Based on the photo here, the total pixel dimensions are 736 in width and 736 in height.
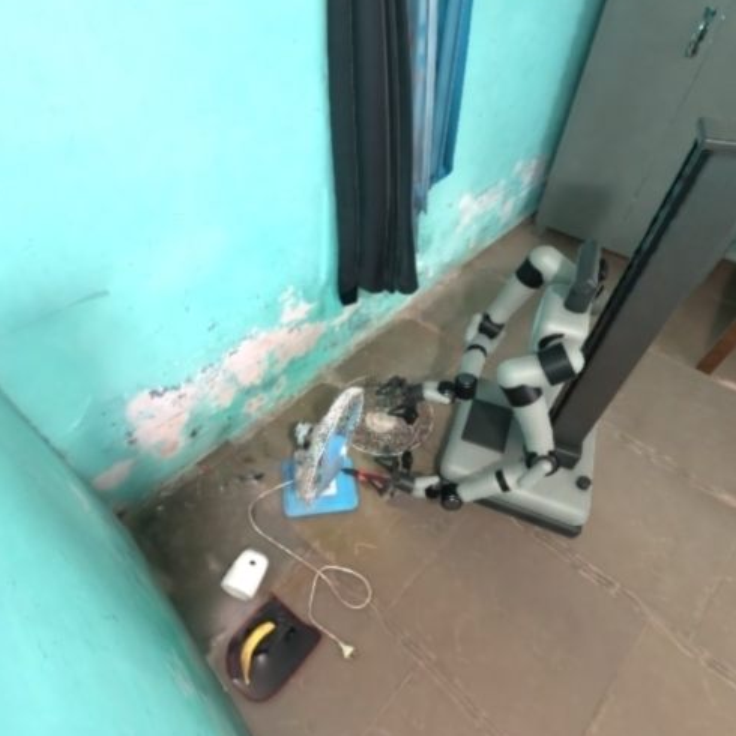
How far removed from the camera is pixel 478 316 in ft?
4.884

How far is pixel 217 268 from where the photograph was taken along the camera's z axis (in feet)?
4.339

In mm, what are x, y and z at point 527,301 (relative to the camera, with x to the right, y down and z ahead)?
(823, -348, 2431)

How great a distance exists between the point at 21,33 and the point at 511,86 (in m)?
1.900

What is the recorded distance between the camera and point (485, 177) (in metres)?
2.303

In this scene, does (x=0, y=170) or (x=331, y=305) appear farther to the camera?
(x=331, y=305)

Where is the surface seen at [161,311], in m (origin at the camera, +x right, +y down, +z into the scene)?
(-0.606, -0.163, 1.251)

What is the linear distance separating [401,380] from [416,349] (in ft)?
2.785

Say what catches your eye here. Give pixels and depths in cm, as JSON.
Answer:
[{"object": "white tapered cylinder", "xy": [241, 588], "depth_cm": 134.1}, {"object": "white back wire guard", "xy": [334, 412], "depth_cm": 142.1}]

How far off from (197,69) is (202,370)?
876mm

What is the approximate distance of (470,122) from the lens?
1.942 m

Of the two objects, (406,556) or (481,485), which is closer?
(481,485)

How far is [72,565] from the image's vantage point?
69.1 cm

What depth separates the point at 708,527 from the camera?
1644 mm

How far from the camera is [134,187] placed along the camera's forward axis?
101.5 cm

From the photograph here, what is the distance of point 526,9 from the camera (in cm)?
182.1

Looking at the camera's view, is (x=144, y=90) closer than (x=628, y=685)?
Yes

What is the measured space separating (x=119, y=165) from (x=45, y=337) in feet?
1.481
